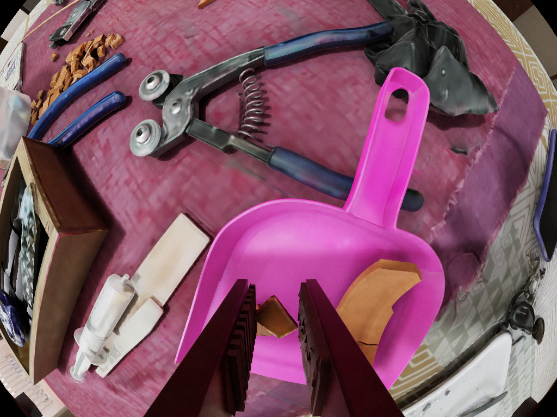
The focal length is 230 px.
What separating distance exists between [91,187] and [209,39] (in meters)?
0.136

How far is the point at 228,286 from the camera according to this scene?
0.119 metres

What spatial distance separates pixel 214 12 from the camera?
0.124 meters

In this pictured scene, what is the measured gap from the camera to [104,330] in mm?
101

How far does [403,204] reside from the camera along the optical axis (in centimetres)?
10.8

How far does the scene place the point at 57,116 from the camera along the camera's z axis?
0.124m

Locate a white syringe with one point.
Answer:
[113,296]

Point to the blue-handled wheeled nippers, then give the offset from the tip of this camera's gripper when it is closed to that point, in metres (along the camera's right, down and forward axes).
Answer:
[319, 177], offset (0.021, -0.052, 0.028)

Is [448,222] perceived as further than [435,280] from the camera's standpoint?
Yes

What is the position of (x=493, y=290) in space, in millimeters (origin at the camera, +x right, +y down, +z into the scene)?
(183, 70, 121)

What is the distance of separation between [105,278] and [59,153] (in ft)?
0.350

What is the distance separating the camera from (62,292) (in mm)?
97

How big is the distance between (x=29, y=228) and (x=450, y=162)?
0.896 feet

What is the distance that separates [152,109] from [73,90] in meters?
0.093

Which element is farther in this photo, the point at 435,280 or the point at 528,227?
the point at 528,227

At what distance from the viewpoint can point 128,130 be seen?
123 millimetres

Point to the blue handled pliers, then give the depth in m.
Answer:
(44, 121), 0.114 m

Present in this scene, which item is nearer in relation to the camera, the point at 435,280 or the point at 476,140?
the point at 435,280

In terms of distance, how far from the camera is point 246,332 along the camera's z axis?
0.175 feet

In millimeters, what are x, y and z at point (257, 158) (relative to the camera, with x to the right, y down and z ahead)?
(-11, -26, 115)
